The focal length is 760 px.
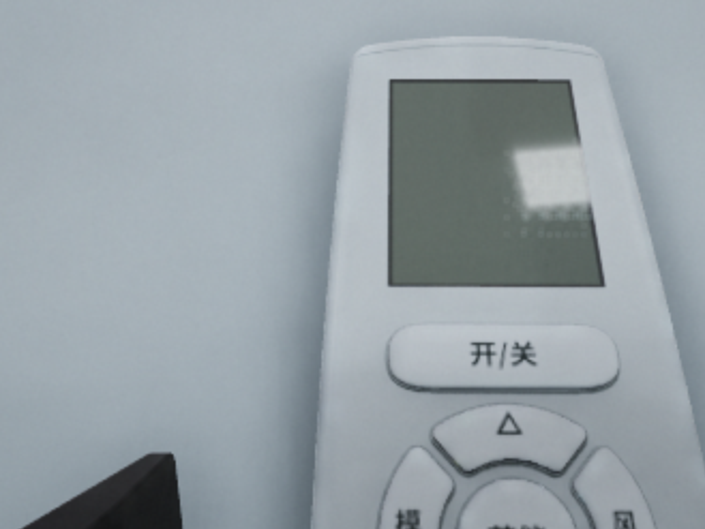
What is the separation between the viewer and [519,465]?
0.099m

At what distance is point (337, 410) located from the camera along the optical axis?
104mm

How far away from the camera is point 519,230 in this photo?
116 millimetres

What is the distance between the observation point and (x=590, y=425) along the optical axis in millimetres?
101

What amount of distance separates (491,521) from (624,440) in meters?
0.021

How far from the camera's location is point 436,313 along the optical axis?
0.362 ft

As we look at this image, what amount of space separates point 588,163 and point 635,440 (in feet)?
0.148

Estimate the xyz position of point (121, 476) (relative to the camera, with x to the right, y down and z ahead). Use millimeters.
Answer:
(-23, 21, 80)

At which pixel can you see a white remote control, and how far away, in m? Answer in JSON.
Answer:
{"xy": [448, 403], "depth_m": 0.104}

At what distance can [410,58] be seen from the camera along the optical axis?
135 mm

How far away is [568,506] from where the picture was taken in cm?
9.7

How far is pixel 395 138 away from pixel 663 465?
0.064 m

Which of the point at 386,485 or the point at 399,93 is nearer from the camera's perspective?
the point at 386,485

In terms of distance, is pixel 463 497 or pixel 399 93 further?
pixel 399 93

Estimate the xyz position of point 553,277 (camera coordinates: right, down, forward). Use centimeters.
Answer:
(3.0, 0.2, 11.2)

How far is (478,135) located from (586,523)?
0.062m

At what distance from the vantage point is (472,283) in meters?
0.112
